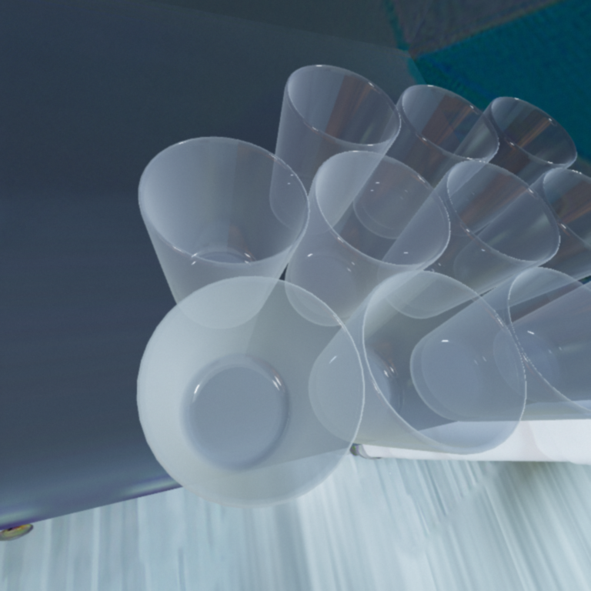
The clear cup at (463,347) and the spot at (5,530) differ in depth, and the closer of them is the clear cup at (463,347).
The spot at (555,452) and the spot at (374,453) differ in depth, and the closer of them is the spot at (555,452).
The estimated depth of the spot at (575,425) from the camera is 0.195 m.
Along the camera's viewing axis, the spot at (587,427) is 0.189 m out.
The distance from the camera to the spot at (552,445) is 0.210 m.
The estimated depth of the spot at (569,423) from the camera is 0.197 m.
